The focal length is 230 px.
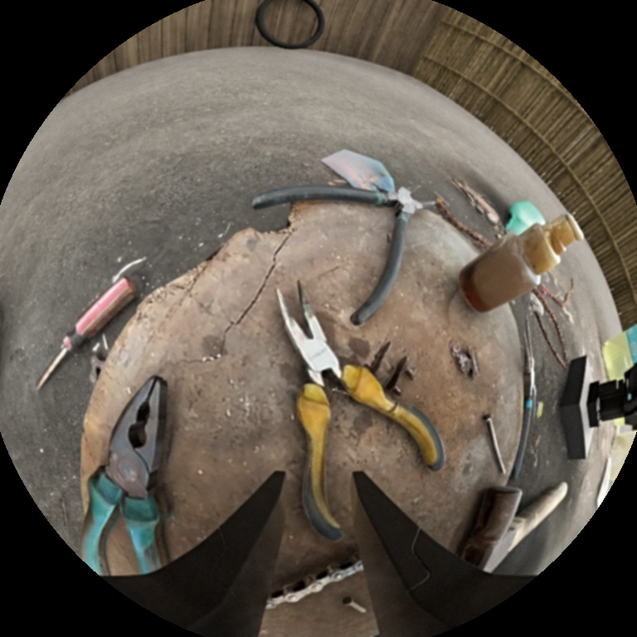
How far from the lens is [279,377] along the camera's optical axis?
0.103 m

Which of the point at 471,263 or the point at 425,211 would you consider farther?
the point at 425,211

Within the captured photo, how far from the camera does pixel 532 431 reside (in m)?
0.179

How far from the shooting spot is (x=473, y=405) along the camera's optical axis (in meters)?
0.122

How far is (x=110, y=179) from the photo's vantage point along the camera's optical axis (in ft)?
0.598

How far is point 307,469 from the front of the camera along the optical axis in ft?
0.277

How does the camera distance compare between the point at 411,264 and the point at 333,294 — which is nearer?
the point at 333,294

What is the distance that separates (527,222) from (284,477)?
0.705 metres

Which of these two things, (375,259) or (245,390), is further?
(375,259)

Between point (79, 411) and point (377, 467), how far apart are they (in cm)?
21.9

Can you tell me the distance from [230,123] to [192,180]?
20.5 cm

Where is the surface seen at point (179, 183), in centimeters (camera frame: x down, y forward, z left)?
(-14.0, 18.3, 14.4)

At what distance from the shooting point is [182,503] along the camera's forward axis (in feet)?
0.232

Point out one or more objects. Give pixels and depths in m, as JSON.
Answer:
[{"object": "brownish bottle", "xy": [520, 255], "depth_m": 0.099}, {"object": "dark grey handled pliers", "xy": [393, 268], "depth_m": 0.126}, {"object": "teal handled pliers", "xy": [132, 467], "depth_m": 0.062}, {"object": "silver bicycle chain", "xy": [337, 575], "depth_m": 0.061}, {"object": "red handled screwdriver", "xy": [121, 289], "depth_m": 0.123}, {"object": "yellow handled pliers", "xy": [316, 399], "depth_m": 0.092}]

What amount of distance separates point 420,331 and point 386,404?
0.176 ft

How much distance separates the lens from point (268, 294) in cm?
11.5

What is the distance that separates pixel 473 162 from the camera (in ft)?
1.702

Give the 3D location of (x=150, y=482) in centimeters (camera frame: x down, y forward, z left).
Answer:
(7.0, 6.4, 7.2)
